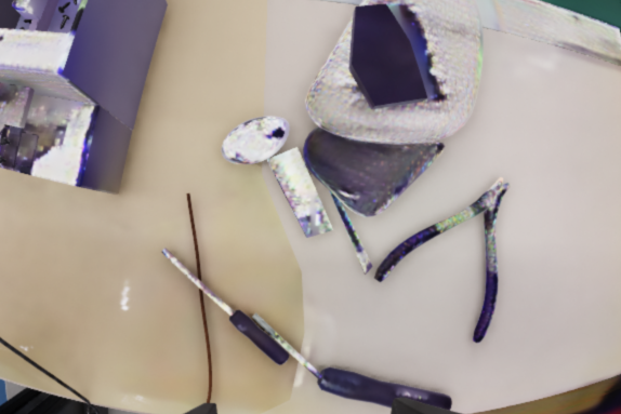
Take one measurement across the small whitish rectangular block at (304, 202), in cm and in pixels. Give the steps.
Real size ≈ 6.8 cm
Edges: (282, 153), (318, 234)
Apparent size = √((318 − 282)² + (234 − 153)²) = 89 px
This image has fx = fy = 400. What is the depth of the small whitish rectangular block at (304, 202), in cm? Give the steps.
Depth = focal length × real size / apparent size = 400 × 6.8 / 89 = 30.6 cm
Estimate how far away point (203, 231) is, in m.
0.304
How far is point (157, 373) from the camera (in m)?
0.282
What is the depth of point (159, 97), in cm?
32.0
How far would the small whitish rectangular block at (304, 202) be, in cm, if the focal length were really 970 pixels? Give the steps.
Depth = focal length × real size / apparent size = 970 × 6.8 / 89 = 74.1 cm
